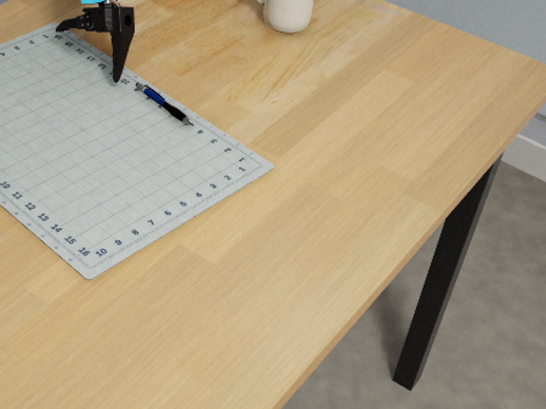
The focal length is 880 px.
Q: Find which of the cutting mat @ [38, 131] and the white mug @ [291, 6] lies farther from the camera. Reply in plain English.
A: From the camera's viewpoint, the farther of the cutting mat @ [38, 131] and the white mug @ [291, 6] is the white mug.
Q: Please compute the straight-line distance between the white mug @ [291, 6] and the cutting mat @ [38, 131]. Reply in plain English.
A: Taking depth into account, the white mug @ [291, 6] and the cutting mat @ [38, 131] are 1.5 ft apart.
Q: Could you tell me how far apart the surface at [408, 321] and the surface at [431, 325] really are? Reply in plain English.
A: Going straight from the surface at [408, 321] to the surface at [431, 325] covers 0.9 ft.
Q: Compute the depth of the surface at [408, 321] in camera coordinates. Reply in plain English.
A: In camera coordinates, the surface at [408, 321] has a depth of 6.5 ft.
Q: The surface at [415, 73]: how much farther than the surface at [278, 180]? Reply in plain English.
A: The difference in camera distance, the surface at [415, 73] minus the surface at [278, 180], is 0.7 ft.
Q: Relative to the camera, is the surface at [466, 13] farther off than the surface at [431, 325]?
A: yes
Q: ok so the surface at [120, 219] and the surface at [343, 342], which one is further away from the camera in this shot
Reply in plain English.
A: Looking at the surface at [120, 219] and the surface at [343, 342], the one further back is the surface at [343, 342].
